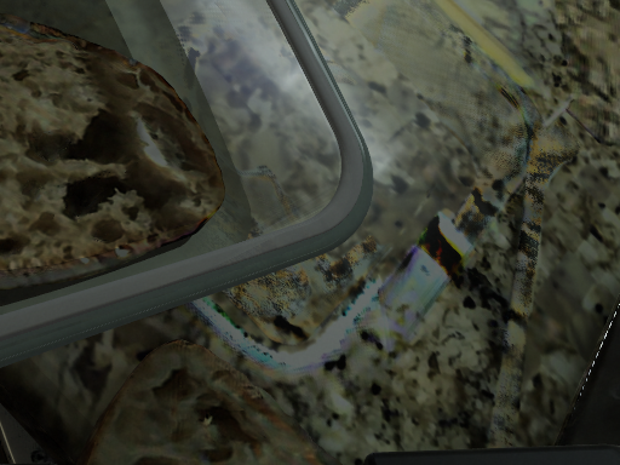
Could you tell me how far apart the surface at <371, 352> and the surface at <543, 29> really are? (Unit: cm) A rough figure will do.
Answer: 20
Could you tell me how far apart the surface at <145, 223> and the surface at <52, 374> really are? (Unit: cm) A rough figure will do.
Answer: 5
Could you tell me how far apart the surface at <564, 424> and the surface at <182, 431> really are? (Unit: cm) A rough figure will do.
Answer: 13
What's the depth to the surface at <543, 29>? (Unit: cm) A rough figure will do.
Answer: 36
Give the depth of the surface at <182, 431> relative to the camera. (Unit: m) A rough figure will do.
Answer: 0.21
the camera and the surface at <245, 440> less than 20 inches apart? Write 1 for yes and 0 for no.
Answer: 1
